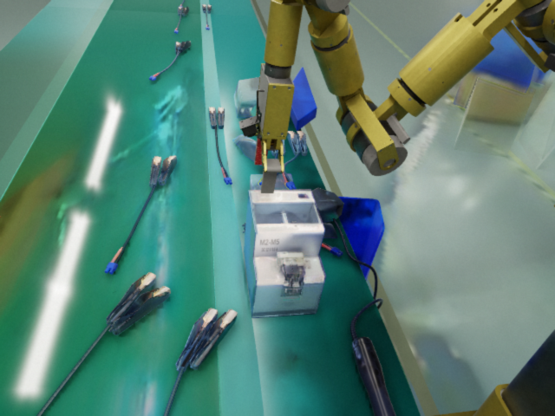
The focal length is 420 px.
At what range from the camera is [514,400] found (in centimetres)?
66.8

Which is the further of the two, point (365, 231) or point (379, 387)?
point (365, 231)

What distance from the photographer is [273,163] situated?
27.95 inches

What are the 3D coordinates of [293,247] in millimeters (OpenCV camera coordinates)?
(29, 72, 779)

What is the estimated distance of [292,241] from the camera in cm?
76.8

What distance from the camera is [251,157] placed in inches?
48.70

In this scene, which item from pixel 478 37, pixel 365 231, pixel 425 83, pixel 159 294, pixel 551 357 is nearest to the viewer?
pixel 551 357

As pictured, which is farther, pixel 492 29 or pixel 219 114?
pixel 219 114

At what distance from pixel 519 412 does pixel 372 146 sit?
1.572 ft

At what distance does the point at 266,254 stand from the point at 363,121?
29.3 cm

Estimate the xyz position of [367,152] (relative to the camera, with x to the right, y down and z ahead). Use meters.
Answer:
(0.157, -0.096, 0.741)

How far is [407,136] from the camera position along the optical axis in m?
0.73

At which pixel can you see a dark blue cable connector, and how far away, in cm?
(211, 336), 76.0 cm

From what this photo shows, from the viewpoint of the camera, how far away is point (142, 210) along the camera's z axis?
101.9 centimetres

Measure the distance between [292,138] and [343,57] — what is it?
680mm

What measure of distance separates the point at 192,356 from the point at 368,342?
0.996 feet

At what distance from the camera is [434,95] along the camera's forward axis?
70.0 centimetres

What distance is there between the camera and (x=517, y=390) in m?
0.66
